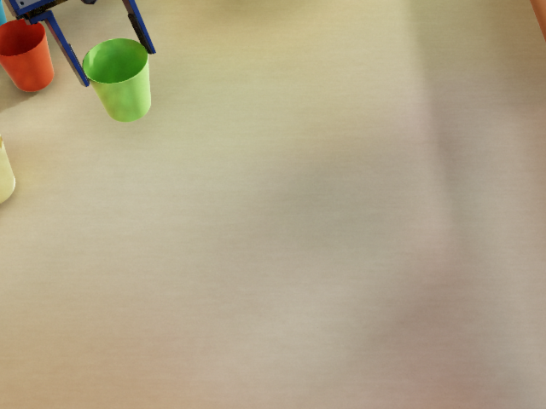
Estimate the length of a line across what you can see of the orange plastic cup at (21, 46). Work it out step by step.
Real span ≈ 10.2 cm
Edges: (5, 23), (49, 83)
Apparent span = √((49 - 5)² + (83 - 23)²) = 74 px
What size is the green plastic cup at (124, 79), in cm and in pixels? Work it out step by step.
Real span ≈ 10.2 cm
Edges: (105, 41), (143, 116)
Apparent span = √((143 - 105)² + (116 - 41)²) = 84 px
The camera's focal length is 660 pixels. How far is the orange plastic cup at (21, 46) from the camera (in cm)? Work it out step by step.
Distance = focal length × real span / apparent span = 660 × 10.2 / 74 = 91.0 cm
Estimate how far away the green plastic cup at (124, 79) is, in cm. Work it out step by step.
Distance = focal length × real span / apparent span = 660 × 10.2 / 84 = 80.1 cm
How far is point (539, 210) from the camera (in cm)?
79.3
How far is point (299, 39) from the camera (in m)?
1.005
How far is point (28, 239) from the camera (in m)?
0.789
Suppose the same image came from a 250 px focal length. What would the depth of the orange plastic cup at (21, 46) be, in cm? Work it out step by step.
Distance = focal length × real span / apparent span = 250 × 10.2 / 74 = 34.5 cm
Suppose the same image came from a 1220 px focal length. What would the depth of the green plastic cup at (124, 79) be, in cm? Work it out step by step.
Distance = focal length × real span / apparent span = 1220 × 10.2 / 84 = 148.1 cm
